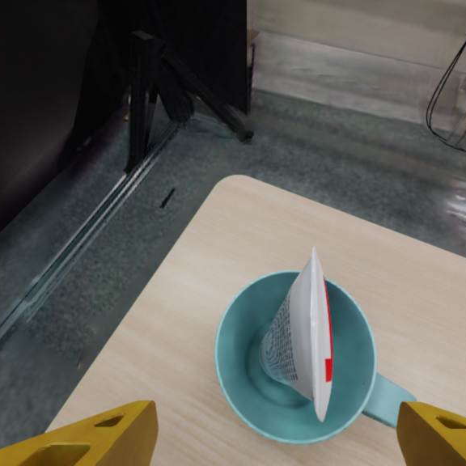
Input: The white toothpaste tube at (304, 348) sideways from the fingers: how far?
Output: 13 millimetres right.
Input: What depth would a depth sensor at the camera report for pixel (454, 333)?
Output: About 252 millimetres.
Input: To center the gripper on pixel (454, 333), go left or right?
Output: Right.
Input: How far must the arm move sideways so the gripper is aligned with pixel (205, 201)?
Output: 70 millimetres left.
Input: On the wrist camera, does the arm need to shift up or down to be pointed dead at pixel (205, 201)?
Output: Up.
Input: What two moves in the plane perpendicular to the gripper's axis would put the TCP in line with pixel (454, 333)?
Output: 163 millimetres right, 81 millimetres down.
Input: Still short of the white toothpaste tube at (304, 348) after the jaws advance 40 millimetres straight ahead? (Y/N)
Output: N.
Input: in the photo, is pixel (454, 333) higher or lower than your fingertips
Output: Higher.
